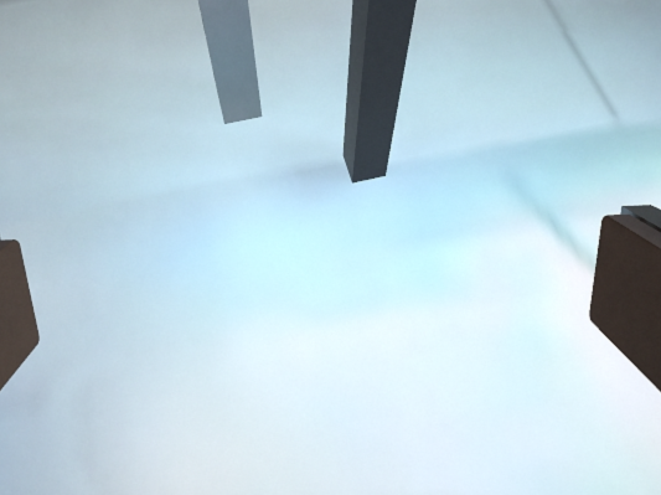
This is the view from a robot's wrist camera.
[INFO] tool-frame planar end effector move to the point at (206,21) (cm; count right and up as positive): (-6.9, +3.2)
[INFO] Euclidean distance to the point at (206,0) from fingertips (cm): 40.5
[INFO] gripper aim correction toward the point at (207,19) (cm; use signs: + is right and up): (-6.8, +3.4)
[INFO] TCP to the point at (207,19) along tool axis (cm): 40.8
